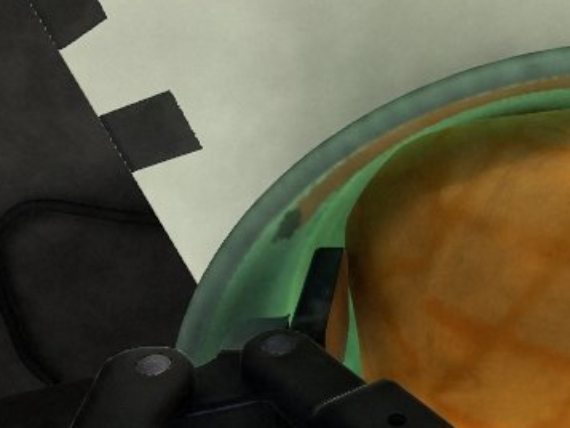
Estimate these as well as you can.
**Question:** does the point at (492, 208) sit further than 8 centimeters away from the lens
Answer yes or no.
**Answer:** yes

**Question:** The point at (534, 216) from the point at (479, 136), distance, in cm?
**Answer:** 2.2 centimeters or so.

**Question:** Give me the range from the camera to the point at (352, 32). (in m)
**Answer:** Around 0.194 meters.

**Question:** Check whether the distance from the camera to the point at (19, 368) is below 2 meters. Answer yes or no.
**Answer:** yes

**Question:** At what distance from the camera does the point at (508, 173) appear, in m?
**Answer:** Depth: 0.128 meters.

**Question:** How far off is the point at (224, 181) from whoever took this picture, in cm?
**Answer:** Somewhere near 22.1 centimeters.

